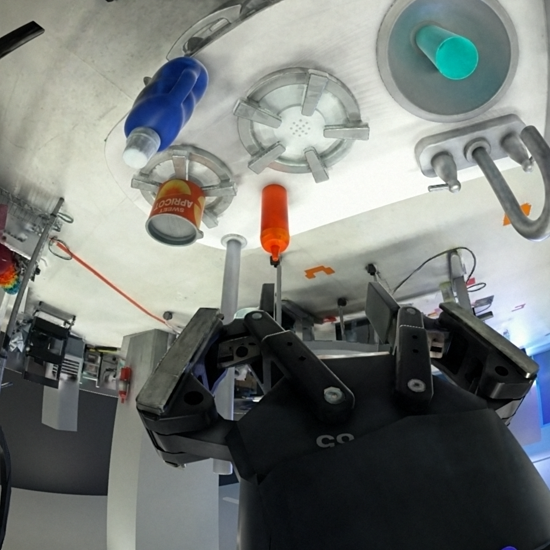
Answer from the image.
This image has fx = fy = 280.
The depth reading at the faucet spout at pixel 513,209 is 8.1 in.
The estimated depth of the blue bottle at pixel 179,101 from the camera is 6.7 in.
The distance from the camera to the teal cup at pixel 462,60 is 7.4 in.
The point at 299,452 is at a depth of 2.4 in.
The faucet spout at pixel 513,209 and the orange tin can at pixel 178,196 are 14.1 in apart.
